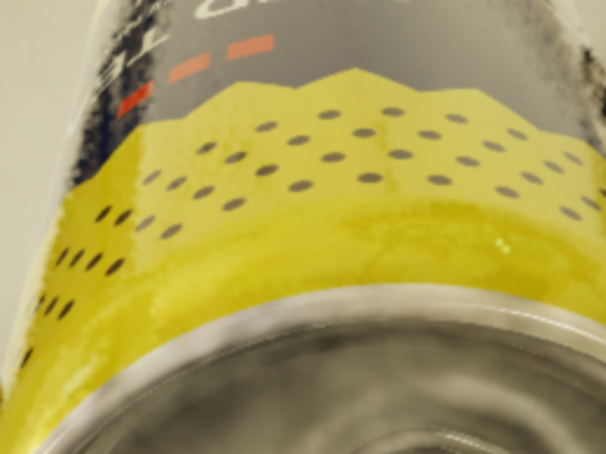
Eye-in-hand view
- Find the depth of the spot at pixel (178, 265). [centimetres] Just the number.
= 12.2
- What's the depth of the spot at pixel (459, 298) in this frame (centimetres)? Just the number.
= 11.2
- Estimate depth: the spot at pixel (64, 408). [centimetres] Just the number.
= 12.0
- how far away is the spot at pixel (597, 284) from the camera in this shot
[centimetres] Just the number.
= 12.0
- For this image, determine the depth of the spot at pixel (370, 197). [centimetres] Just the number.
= 12.2
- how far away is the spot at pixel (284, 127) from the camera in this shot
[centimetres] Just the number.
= 13.5
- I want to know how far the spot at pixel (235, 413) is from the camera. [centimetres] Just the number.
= 11.9
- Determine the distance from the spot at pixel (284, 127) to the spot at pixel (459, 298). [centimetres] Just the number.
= 2.7
